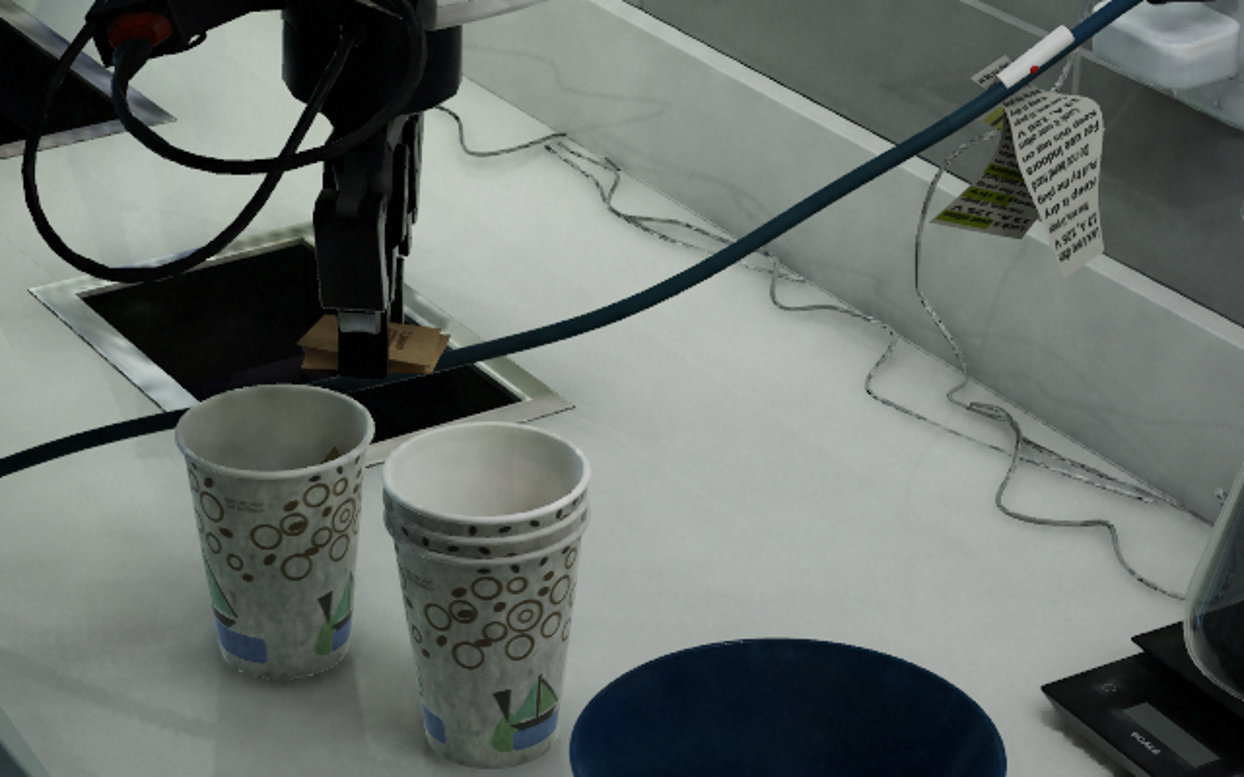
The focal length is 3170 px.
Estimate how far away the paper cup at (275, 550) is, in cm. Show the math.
Real size ≈ 13.5 cm
Opposite edges: (275, 384), (275, 677)
Size in pixels = 677 - 384 = 293 px
Depth = focal length · real size / size in pixels = 3170 · 13.5 / 293 = 146.1 cm
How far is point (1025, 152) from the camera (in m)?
1.465
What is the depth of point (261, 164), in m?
1.144
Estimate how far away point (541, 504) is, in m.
1.392
